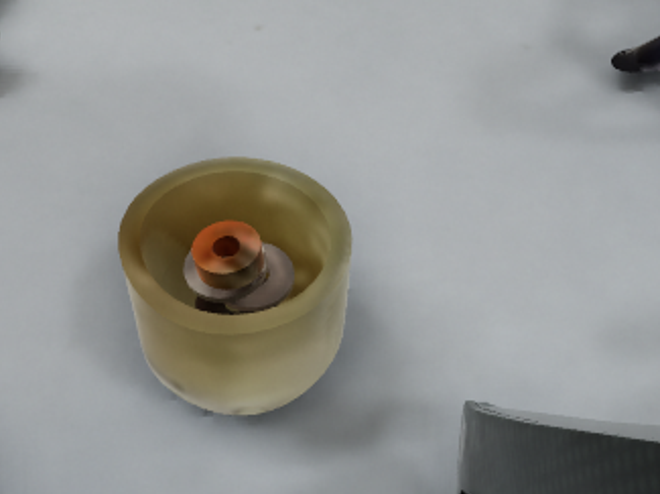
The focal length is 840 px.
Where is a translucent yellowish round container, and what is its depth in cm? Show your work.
Pixel: (299, 330)
Endpoints: (215, 158), (274, 408)
Span in pixels = √((274 − 215)² + (408 − 158)²) = 257 px
Actual span ≈ 3.5 cm
Depth = focal length × actual span ÷ span in pixels = 840 × 3.5 ÷ 257 = 11.4 cm
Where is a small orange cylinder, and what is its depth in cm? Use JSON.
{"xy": [238, 277], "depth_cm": 10.8}
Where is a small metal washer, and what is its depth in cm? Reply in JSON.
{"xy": [195, 289], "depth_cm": 11.2}
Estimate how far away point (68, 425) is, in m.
0.114
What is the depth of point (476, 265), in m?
0.129
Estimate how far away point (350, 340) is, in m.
0.122
